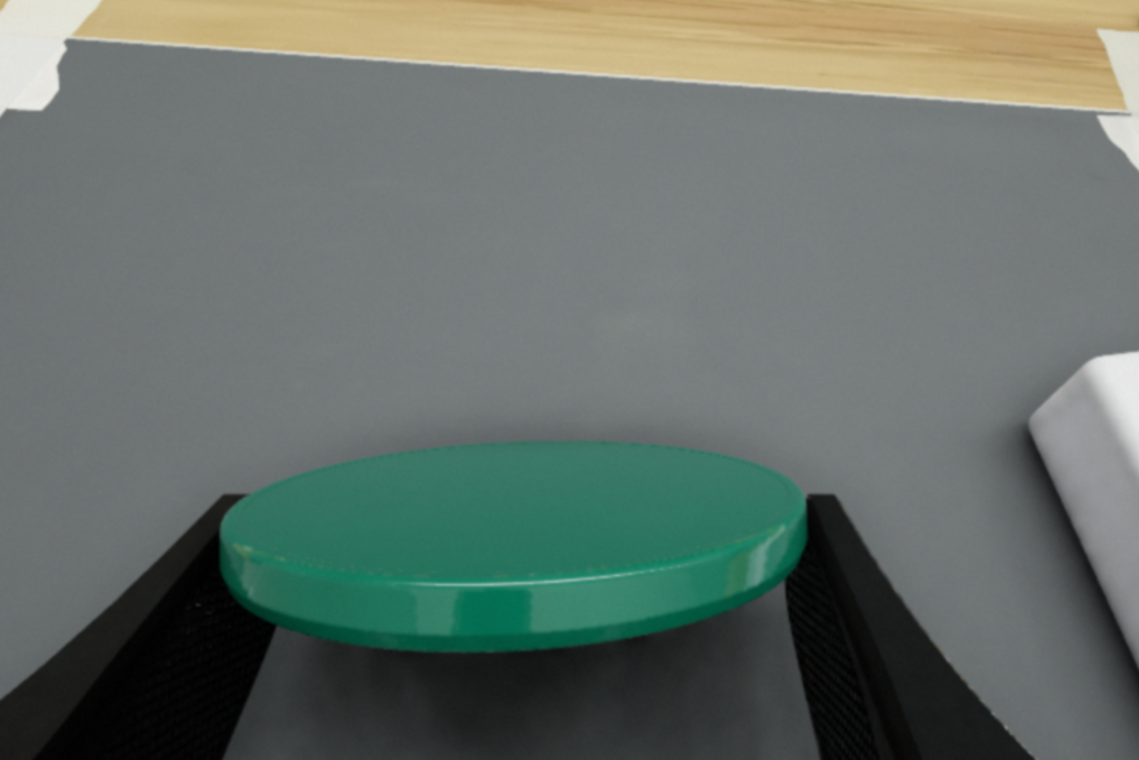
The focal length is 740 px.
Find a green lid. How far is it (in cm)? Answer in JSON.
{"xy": [366, 570], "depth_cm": 7.9}
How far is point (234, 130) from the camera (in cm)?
21.6
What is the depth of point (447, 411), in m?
0.170
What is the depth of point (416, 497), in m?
0.111
